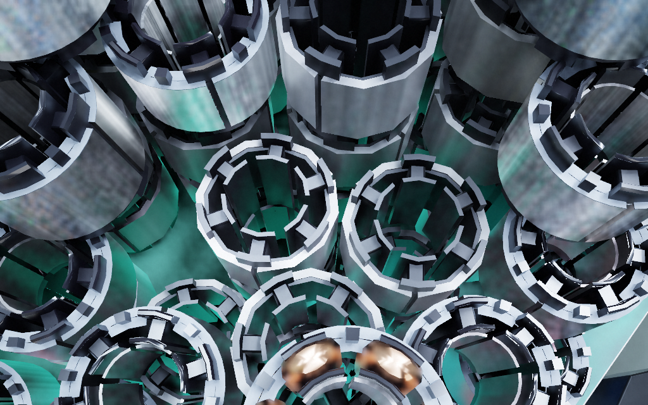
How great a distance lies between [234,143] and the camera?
0.507ft

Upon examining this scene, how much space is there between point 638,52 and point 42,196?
12.0 cm

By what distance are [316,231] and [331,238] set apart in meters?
0.016

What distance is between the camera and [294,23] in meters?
0.125

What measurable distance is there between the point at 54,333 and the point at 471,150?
11.4 centimetres

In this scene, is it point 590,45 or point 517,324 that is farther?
point 517,324

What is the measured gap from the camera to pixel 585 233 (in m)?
0.126

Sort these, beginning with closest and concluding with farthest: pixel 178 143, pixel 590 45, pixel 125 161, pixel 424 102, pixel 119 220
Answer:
pixel 590 45 < pixel 125 161 < pixel 178 143 < pixel 119 220 < pixel 424 102

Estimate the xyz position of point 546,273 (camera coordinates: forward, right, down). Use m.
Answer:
(0.139, 0.055, 0.017)

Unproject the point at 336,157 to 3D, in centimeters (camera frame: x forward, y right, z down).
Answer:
(15.3, 0.3, -1.2)

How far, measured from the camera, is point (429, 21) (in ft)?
0.412

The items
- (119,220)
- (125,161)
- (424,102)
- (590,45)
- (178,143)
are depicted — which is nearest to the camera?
(590,45)

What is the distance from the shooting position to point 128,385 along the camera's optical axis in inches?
5.68

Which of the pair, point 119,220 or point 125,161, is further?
point 119,220

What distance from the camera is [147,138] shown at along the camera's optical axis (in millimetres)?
199

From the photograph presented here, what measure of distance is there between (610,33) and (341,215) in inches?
4.29

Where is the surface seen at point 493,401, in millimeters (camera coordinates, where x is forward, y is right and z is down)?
(139, 42, 49)

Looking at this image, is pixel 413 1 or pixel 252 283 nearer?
pixel 413 1

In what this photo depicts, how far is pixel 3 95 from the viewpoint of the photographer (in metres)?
0.124

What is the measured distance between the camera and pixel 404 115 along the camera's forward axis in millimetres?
141

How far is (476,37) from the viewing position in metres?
0.132

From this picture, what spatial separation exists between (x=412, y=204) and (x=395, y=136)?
0.020 m
